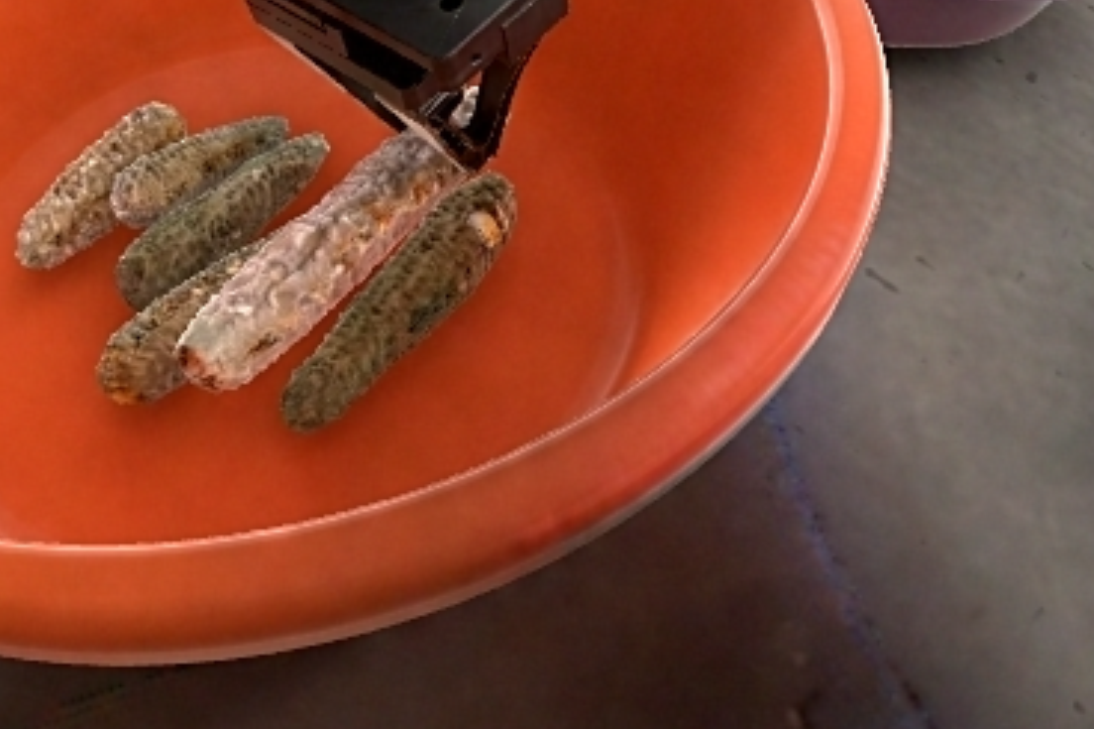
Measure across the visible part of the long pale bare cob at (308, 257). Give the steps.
Physical size ~ 2.7 cm
Opposite edges: (282, 229), (344, 295)
Size in pixels = sqrt((344 - 282)**2 + (295 - 229)**2) = 91 px
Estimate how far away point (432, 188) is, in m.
0.333
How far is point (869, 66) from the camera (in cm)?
29.1
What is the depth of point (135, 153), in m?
0.384
